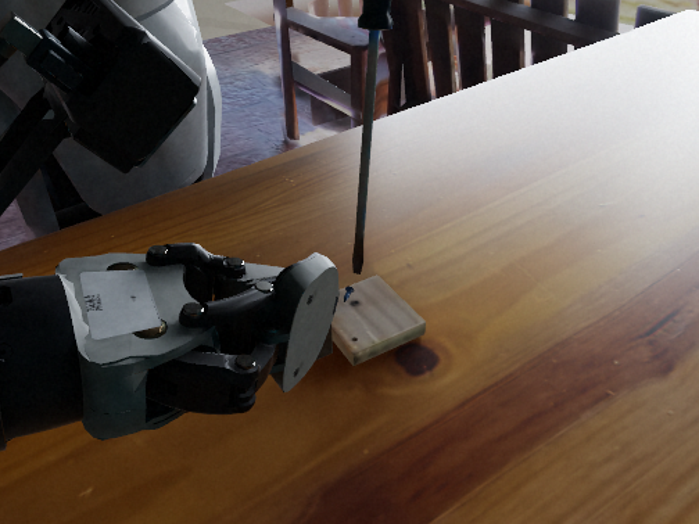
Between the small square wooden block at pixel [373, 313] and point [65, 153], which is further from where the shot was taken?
point [65, 153]
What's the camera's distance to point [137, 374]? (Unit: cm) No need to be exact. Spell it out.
twenty centimetres
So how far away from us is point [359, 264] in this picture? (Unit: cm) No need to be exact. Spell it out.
thirty-seven centimetres
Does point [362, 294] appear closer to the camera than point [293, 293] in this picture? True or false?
false
